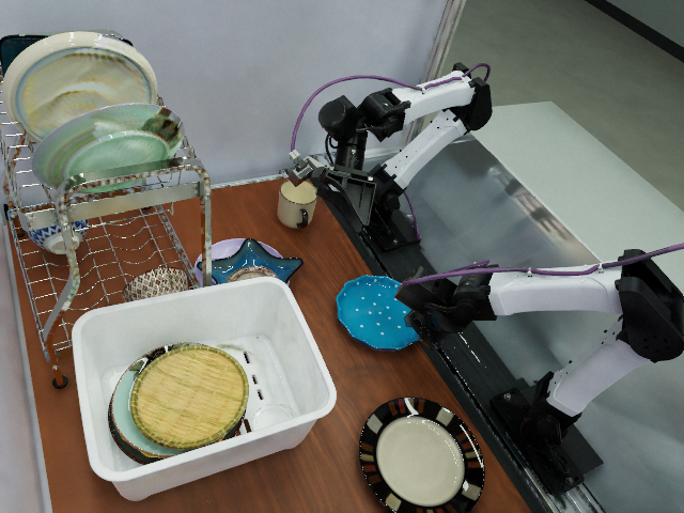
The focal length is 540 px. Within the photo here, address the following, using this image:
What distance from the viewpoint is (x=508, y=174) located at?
1.620m

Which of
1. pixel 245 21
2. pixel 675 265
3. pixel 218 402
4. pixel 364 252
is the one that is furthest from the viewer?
pixel 675 265

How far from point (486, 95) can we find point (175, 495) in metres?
0.955

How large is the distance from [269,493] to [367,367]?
306mm

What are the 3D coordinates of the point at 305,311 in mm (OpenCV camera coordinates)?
(-77, 115, 1126)

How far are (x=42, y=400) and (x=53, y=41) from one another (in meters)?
0.566

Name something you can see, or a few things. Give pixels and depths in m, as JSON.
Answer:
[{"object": "cream mug", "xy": [293, 211], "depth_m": 1.241}, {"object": "patterned plate", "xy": [429, 478], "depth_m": 0.921}, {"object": "metal dish rack", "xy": [134, 198], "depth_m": 0.745}, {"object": "yellow woven pattern plate", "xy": [207, 409], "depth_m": 0.839}]

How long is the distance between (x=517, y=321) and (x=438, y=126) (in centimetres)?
47.3

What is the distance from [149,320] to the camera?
88.4 centimetres

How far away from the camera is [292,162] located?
4.878ft

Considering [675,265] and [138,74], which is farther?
[675,265]

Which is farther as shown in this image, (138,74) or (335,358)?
(335,358)

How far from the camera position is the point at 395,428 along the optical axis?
0.973 m

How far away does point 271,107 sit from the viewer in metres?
1.321

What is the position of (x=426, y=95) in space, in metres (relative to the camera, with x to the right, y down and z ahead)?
(0.170, -0.322, 1.076)

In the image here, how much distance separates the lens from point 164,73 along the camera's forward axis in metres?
1.131

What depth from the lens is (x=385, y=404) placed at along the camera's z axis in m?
0.981

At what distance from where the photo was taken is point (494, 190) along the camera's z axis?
154.9cm
